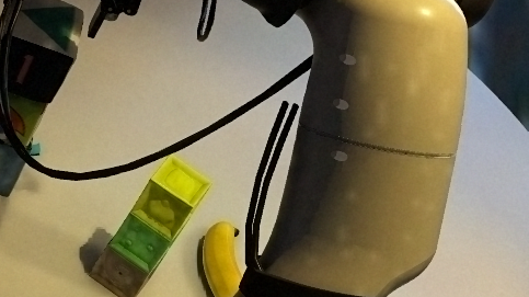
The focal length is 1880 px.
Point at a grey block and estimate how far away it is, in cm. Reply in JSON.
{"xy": [103, 272], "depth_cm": 202.5}
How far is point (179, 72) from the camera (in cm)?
235.6
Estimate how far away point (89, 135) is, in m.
2.196
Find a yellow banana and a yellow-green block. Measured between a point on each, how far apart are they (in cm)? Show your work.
Yellow banana: at (219, 254), depth ~ 209.4 cm
Yellow-green block: at (163, 189), depth ~ 193.4 cm
Gap across the image ~ 9.5 cm
Depth gap = 209.4 - 193.4 = 16.0 cm
Total distance = sqrt(gap across the image**2 + depth gap**2) = sqrt(9.5**2 + 16.0**2) = 18.6 cm
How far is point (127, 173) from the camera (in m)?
2.178
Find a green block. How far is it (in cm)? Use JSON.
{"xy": [148, 250], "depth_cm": 198.2}
